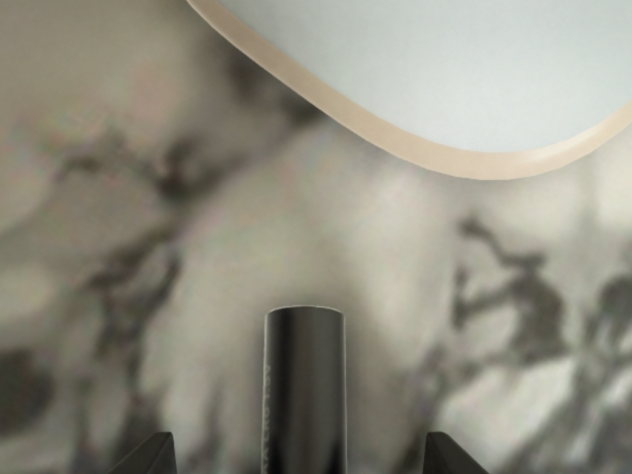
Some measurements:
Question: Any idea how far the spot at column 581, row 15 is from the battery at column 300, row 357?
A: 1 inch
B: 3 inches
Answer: B

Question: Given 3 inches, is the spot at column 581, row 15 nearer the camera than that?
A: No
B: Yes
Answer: A

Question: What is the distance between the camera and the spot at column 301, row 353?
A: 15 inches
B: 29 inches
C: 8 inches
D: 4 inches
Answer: D

